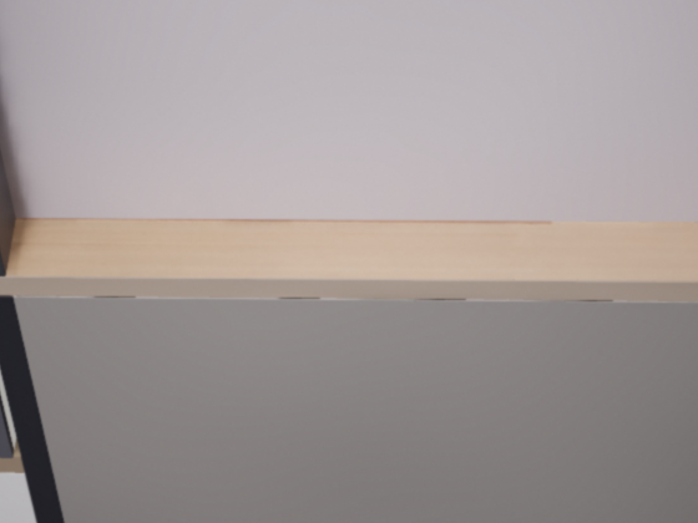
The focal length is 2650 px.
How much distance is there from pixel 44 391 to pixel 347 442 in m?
0.126

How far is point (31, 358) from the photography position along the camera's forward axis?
1.061 metres

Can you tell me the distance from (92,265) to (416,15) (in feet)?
0.561

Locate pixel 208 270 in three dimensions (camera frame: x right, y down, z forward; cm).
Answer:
(-5.4, 0.4, 101.9)

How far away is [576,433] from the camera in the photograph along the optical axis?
3.547ft

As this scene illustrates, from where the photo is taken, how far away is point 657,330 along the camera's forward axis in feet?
3.372

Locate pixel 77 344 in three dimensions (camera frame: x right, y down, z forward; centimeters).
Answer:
(-10.8, 3.3, 105.2)

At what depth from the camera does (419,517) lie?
1132mm

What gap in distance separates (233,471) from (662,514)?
0.597 ft

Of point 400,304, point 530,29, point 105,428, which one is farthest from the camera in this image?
point 105,428

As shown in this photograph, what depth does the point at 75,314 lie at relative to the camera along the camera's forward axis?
1038 millimetres

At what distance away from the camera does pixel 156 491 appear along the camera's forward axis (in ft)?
3.697

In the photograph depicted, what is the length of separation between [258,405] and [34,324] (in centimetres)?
9.9

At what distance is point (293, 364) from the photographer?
3.462ft

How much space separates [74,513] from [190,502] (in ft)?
0.171

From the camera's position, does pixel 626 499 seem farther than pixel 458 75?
Yes

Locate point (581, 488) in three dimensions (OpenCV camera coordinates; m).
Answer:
(0.097, 0.095, 1.110)

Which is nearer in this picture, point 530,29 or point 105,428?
point 530,29

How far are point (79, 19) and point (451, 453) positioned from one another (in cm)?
25.9

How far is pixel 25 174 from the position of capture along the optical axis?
40.22 inches

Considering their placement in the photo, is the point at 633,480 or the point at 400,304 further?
the point at 633,480

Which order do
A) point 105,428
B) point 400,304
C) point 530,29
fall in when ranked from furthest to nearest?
1. point 105,428
2. point 400,304
3. point 530,29

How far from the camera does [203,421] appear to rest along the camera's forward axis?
1087 mm
